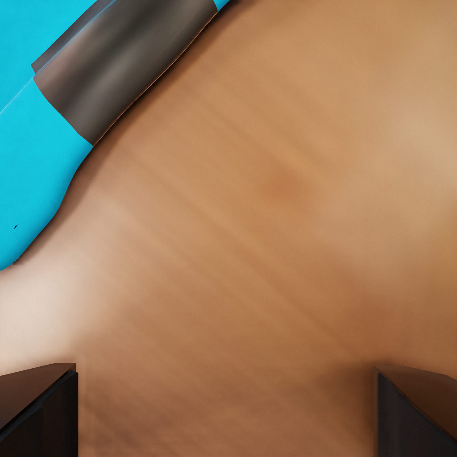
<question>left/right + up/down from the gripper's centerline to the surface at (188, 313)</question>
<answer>Left by 0.7 cm and up by 1.8 cm.</answer>
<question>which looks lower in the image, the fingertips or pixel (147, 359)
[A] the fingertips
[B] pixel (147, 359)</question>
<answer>A</answer>
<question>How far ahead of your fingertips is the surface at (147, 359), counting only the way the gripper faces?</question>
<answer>0.5 cm.</answer>
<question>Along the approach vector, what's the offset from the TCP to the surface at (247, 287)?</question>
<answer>0.5 cm.</answer>
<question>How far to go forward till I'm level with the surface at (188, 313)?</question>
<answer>0.5 cm.</answer>
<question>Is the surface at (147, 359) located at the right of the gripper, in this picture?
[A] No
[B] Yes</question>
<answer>A</answer>
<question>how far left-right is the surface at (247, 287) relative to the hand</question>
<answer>Right by 0.5 cm.</answer>
